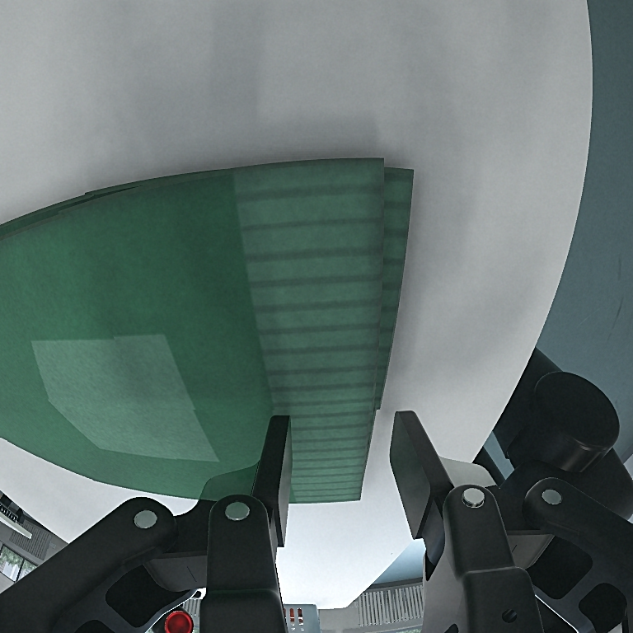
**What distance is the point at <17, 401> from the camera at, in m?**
0.103

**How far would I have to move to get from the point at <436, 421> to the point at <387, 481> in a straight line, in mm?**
51

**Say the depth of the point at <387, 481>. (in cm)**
14.3

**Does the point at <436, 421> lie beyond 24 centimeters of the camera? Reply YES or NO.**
NO

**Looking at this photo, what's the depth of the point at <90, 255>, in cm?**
6.7

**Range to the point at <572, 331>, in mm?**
1031

